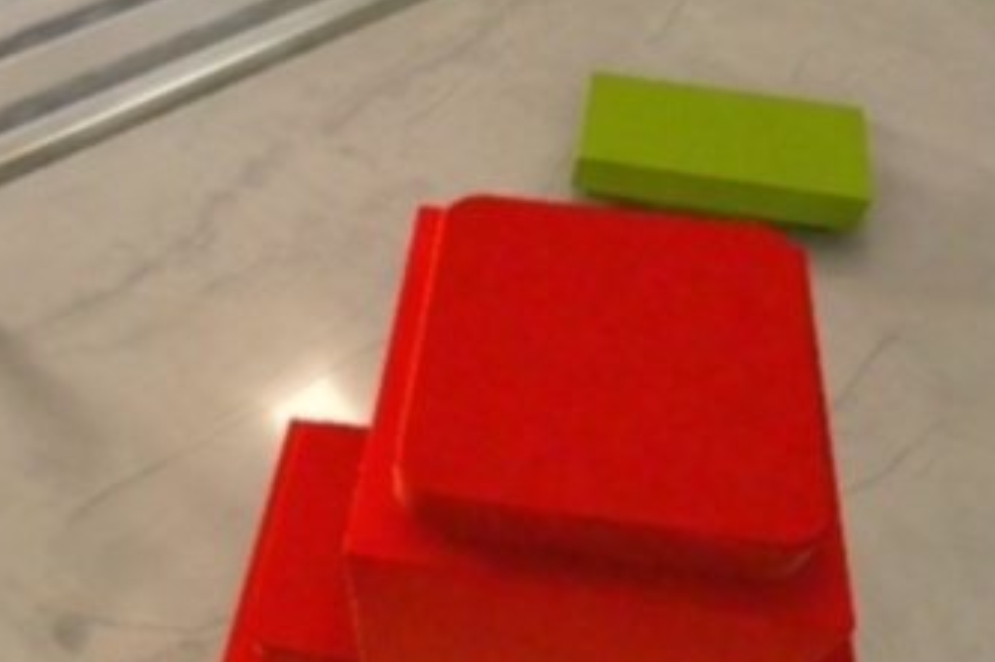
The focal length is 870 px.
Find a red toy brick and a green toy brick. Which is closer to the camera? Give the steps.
Red toy brick: at (558, 472), depth ≈ 5.3 cm
Green toy brick: at (746, 147), depth ≈ 19.8 cm
Compare the depths: 5.3 < 19.8
Closer: red toy brick
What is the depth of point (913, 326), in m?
0.186
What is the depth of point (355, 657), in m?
0.085
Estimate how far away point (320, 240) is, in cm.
20.2
